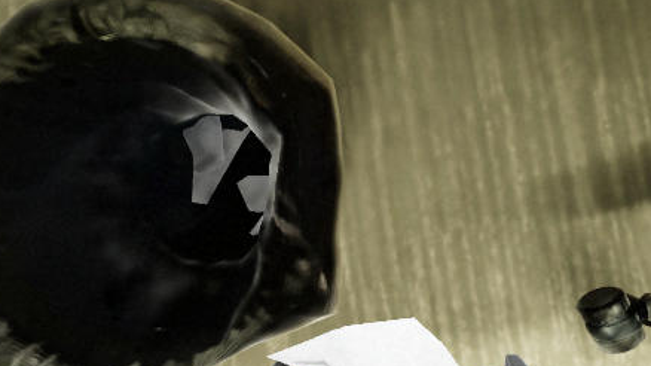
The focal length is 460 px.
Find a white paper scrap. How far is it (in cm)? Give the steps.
Position in the image: (204, 149)
Edges: (200, 119), (207, 172)
Span in the image = √((207 - 200)² + (172 - 119)²) = 53 px
Physical span ≈ 5.6 cm
Depth = focal length · physical span / span in the image = 460 · 5.6 / 53 = 48.6 cm
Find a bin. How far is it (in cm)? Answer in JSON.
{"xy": [37, 247], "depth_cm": 32.5}
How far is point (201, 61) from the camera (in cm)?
29.3
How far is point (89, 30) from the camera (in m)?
0.283
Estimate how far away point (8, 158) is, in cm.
31.0
